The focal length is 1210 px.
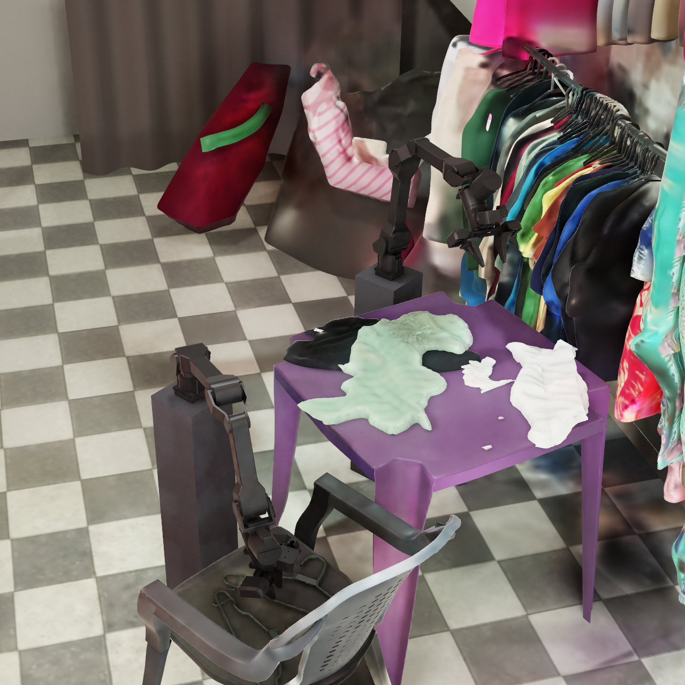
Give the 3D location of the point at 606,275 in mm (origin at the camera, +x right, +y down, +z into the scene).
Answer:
(683, -174, 3116)

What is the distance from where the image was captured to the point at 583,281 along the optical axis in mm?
3089

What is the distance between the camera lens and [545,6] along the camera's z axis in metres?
3.634

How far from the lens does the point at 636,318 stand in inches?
114.42

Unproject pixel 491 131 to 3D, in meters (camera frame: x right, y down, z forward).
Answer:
(0.462, -0.654, 3.735)

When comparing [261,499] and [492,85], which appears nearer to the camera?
[261,499]

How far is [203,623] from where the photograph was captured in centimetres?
243.1

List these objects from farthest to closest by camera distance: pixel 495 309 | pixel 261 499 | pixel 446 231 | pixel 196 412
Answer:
pixel 446 231 > pixel 495 309 > pixel 196 412 > pixel 261 499

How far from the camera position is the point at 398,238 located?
3.371 m

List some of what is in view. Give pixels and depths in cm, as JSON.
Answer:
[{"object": "white garment", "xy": [550, 388], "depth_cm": 291.1}, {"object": "mint green garment", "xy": [389, 383], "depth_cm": 298.0}]

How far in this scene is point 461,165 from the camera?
302.7cm

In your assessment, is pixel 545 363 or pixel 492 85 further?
pixel 492 85

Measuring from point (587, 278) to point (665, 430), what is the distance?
52.9cm

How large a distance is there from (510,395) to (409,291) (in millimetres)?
625

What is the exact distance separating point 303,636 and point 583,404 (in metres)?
0.982

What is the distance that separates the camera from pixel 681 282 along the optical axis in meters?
2.591

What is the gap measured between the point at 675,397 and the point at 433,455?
1.842 feet

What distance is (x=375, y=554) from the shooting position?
284.1 centimetres
